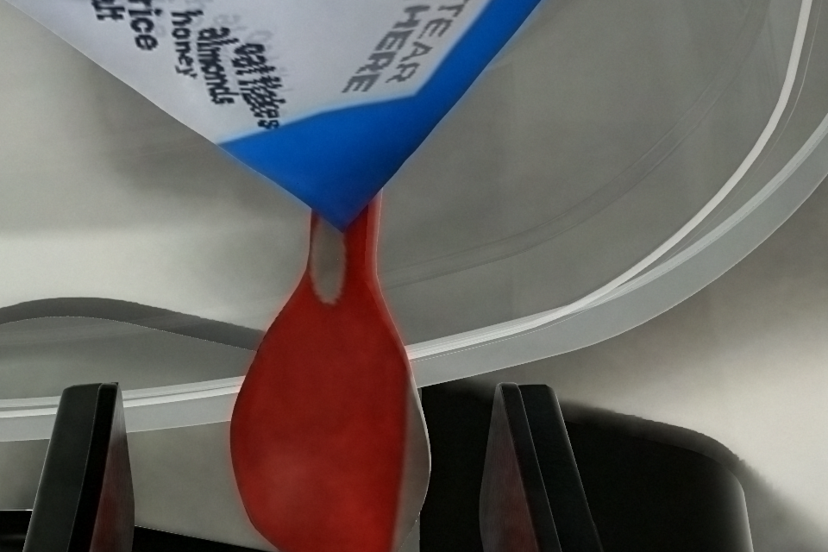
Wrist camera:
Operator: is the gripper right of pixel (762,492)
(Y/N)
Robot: N.
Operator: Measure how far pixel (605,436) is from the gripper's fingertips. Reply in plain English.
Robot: The gap between the jaw tips and pixel (605,436) is about 4.0 inches.
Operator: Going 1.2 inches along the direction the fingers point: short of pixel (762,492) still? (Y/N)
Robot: Y.
